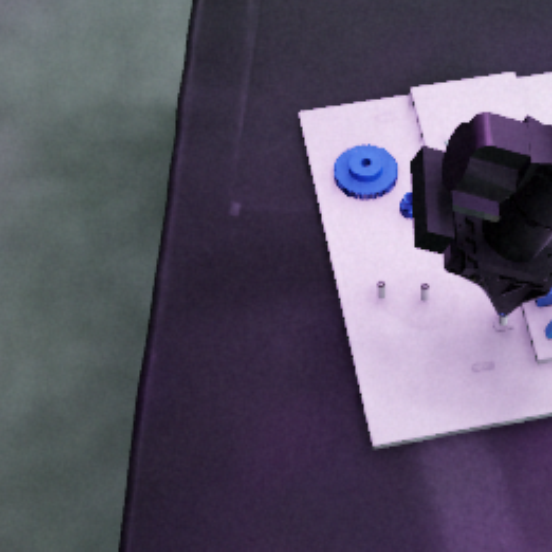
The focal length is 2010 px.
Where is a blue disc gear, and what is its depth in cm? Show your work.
Pixel: (362, 172)
Endpoints: (334, 172), (397, 172)
Size in pixels = 397 - 334 = 63 px
True size ≈ 6.0 cm
Depth = focal length · true size / size in pixels = 2010 · 6.0 / 63 = 191.4 cm
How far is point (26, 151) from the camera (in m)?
2.876
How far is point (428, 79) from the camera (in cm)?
202.2
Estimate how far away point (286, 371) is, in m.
1.805
